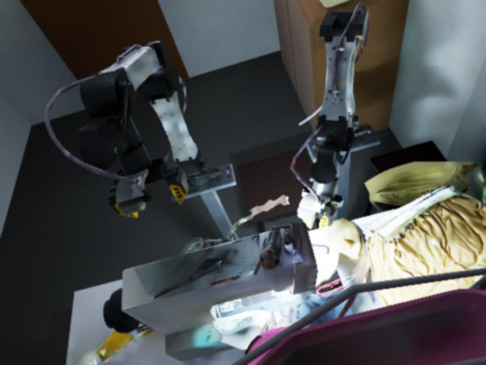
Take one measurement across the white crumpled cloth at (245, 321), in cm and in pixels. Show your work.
Actual span: about 12.9 cm
Opposite edges: (216, 328), (271, 315)
Span in pixels = sqrt((271 - 216)^2 + (328 - 315)^2) = 57 px
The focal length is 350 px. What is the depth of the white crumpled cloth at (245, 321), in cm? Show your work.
Distance = focal length * actual span / span in pixels = 350 * 12.9 / 57 = 79.2 cm
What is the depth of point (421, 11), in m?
1.465
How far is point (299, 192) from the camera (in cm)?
148.7
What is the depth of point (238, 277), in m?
0.664
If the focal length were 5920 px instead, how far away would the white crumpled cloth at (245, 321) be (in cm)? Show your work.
Distance = focal length * actual span / span in pixels = 5920 * 12.9 / 57 = 1339.8 cm
